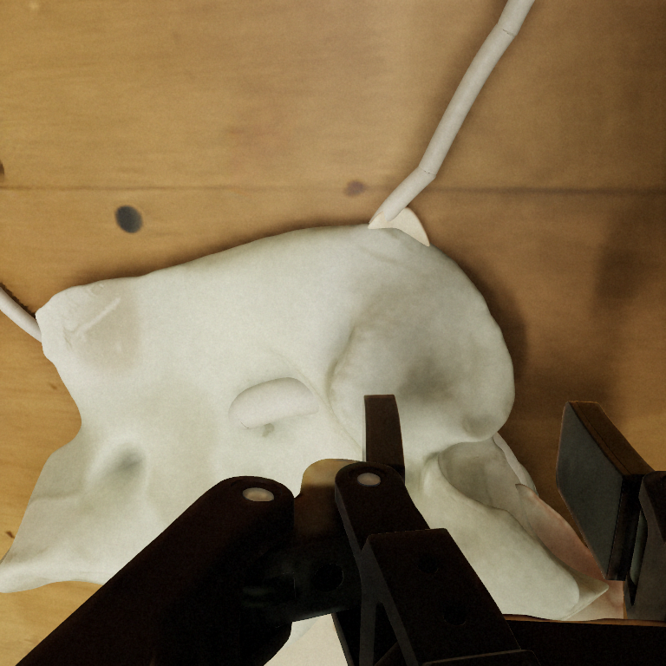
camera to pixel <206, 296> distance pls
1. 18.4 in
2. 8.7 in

2.

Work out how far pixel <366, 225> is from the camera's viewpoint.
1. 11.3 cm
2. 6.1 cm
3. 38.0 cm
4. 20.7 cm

4.

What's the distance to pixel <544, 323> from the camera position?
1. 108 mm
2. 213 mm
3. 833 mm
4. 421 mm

2.

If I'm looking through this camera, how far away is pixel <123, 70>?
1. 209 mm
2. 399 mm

1.

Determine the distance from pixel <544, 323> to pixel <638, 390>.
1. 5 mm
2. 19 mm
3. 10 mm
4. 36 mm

4.

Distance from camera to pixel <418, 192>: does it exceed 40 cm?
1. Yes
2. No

2.

